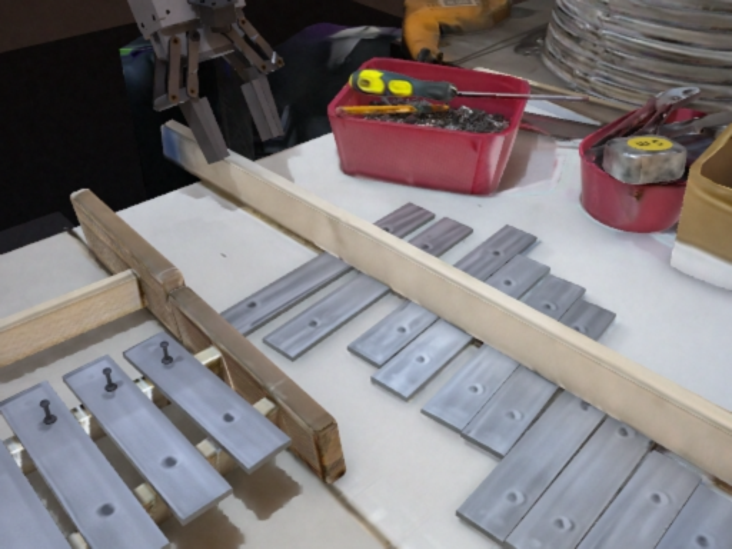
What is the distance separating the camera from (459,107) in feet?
2.795

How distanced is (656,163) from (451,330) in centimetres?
23.7

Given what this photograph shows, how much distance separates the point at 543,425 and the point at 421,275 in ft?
0.500

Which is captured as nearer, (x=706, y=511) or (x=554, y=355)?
(x=706, y=511)

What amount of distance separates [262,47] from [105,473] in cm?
43.0

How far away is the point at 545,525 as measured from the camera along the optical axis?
17.38 inches

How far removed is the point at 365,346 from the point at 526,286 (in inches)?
6.14

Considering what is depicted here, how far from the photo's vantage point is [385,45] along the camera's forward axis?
5.131 ft

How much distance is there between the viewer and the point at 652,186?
0.661 metres

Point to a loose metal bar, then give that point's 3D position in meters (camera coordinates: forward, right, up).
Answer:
[604,459], at (0.482, 0.153, -0.119)

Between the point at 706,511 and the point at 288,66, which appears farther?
the point at 288,66

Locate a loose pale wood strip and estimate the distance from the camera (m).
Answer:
(405,270), 0.601 m

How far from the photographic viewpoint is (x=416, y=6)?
112.0 centimetres

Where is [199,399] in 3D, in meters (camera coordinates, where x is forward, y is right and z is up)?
(0.457, -0.101, -0.076)

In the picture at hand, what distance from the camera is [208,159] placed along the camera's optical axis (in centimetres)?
68.4

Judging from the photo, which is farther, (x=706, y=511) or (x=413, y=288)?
(x=413, y=288)

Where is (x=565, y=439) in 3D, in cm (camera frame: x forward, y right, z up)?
(49.5, 13.1, -10.9)

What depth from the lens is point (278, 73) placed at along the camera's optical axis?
1481 mm

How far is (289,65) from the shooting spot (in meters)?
1.509

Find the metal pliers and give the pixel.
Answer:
(678, 96)
